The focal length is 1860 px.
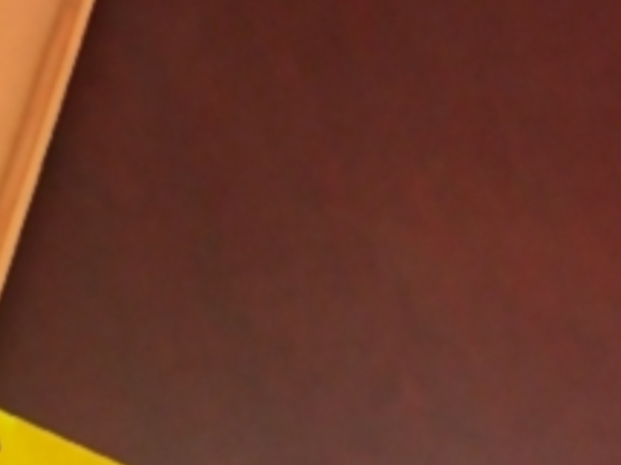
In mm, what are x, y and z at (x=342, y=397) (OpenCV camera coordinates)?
(8, 42, 474)

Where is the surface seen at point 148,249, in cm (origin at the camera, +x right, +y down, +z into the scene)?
(-4.1, 0.5, 47.7)

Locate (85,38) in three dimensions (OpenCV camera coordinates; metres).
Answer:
(-0.059, -0.051, 0.501)

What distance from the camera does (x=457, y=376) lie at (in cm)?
48.7

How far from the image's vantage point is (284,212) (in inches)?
19.46

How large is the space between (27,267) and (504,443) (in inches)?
5.11

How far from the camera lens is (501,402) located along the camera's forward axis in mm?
487

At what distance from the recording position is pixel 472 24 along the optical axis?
0.54 m

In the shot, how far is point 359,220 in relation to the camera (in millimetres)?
500

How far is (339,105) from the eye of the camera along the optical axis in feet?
1.69

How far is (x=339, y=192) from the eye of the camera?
19.78 inches

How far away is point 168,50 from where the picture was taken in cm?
50.7

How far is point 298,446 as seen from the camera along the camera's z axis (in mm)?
464
